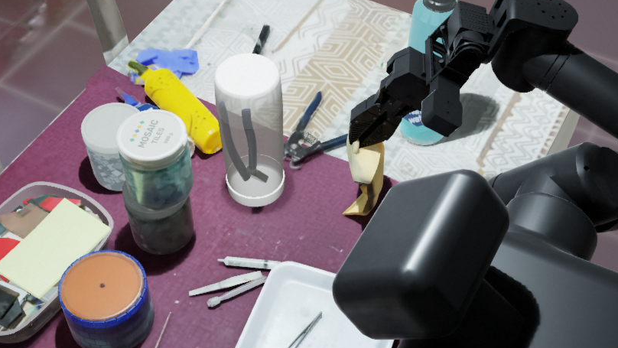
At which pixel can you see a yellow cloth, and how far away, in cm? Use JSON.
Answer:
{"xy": [370, 170], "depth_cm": 140.4}

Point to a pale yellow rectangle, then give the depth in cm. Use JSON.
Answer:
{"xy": [44, 252], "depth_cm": 138.1}

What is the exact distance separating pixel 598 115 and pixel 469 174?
52.1 centimetres

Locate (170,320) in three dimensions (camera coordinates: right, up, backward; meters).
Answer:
(-0.209, -0.221, -1.389)

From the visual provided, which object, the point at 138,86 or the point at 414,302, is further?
the point at 138,86

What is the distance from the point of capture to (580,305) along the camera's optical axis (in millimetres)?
811

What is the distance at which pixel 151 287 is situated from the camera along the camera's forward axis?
142.7cm

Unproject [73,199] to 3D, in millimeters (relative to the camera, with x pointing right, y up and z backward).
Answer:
(-375, -40, -1468)

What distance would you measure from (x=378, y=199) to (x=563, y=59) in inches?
17.00

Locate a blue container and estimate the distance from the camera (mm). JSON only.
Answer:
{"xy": [94, 284], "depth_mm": 1320}

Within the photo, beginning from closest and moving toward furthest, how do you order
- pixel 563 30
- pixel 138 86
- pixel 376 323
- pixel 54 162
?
pixel 376 323 < pixel 563 30 < pixel 54 162 < pixel 138 86

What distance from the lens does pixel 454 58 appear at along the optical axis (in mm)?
1226

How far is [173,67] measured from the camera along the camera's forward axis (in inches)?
68.05

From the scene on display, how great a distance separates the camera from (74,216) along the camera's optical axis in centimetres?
142.5

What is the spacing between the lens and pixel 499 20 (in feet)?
4.032

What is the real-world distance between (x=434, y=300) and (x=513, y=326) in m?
0.110

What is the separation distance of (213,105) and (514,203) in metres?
0.852

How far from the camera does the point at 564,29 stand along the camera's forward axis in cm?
120.4

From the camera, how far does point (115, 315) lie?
1285 millimetres

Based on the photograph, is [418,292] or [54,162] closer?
[418,292]
